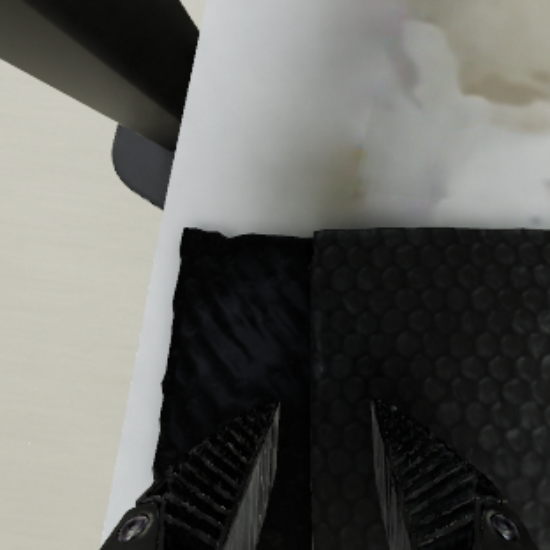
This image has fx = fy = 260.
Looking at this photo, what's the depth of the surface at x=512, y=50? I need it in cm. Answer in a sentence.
The distance from the camera to the surface at x=512, y=50 is 9.0 cm.
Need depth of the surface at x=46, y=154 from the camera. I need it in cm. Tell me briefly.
The surface at x=46, y=154 is at a depth of 100.0 cm.
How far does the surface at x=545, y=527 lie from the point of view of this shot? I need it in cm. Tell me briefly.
The camera depth at the surface at x=545, y=527 is 11.6 cm.
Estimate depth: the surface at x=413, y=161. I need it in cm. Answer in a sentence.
In this image, the depth of the surface at x=413, y=161 is roughly 11.4 cm.
